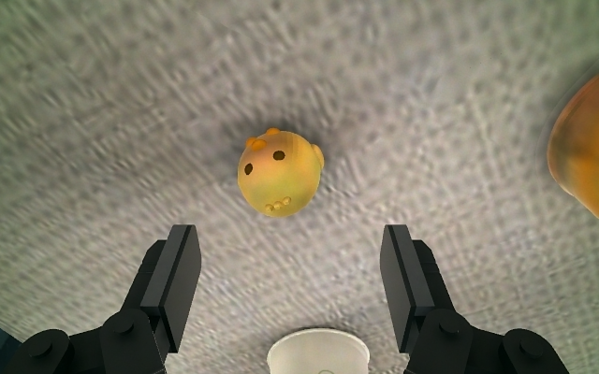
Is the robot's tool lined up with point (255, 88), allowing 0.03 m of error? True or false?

false

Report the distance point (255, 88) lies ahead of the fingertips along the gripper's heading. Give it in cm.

4.9 cm

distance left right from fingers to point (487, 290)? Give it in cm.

11.5 cm to the right

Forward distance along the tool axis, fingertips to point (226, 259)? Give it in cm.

5.1 cm

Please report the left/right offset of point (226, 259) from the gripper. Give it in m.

0.037 m to the left

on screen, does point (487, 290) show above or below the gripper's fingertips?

below

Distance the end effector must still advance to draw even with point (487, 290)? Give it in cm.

5.3 cm

